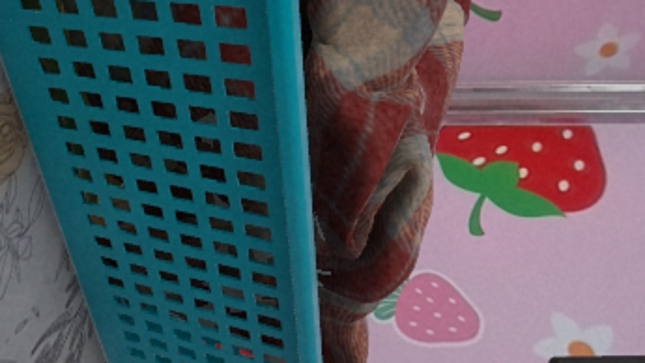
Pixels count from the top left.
depth of point (184, 214)
(in millimetres)
=> Roughly 219mm
How far do you reckon point (210, 128) is from point (602, 23) (millimetres)?
=> Roughly 536mm
Point (210, 128) and point (498, 320): which of them is farther from the lens?
=> Point (498, 320)
I need to know which of point (627, 221) and point (182, 287) is farther from the camera.
=> Point (627, 221)
How far away does point (294, 261) sit from the point where this was shot (millimetres)?
=> Roughly 172mm
Tell me how far into the scene point (602, 23) sits, measured from the camera. (in millimetres)
=> Roughly 570mm
